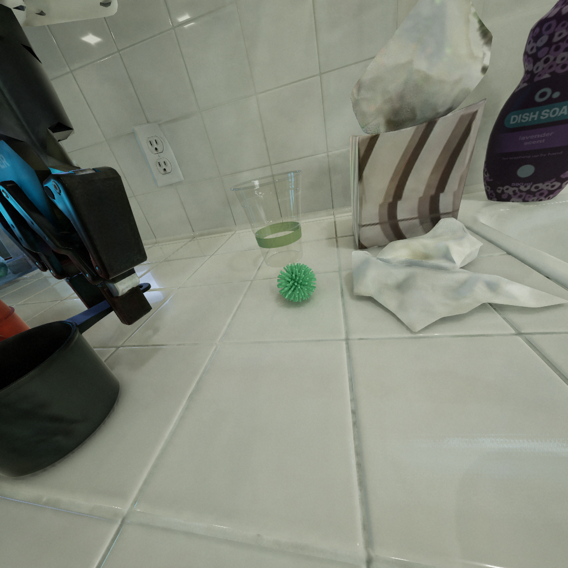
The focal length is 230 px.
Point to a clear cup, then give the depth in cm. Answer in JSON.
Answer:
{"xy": [282, 202], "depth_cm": 26.1}

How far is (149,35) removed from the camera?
0.38m

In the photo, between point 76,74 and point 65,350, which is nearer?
point 65,350

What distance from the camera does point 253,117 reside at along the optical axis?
1.362ft

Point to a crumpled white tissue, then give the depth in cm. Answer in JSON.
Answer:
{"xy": [385, 284], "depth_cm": 20.6}

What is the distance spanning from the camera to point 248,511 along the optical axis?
0.10 meters

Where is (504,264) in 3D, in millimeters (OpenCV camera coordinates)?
(209, -18, 216)

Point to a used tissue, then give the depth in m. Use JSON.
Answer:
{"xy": [432, 250], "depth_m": 0.222}

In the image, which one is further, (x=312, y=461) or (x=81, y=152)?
(x=81, y=152)

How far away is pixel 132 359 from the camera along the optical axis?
20.9 centimetres

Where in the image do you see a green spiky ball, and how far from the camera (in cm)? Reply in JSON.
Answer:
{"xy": [298, 285], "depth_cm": 21.3}

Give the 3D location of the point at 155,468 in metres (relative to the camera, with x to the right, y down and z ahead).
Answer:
(-0.071, 0.102, 0.126)

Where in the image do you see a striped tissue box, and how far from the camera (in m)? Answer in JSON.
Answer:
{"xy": [411, 194], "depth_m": 0.260}

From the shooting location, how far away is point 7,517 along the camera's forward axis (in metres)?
0.12

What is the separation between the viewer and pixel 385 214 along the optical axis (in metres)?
0.28

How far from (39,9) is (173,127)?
0.36 metres

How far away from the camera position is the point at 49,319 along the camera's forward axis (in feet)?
1.05

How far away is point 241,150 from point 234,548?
1.689ft

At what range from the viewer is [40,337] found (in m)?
0.17

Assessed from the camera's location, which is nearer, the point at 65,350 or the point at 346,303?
the point at 65,350

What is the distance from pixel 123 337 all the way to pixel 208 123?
0.41 metres

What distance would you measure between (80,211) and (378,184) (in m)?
0.27
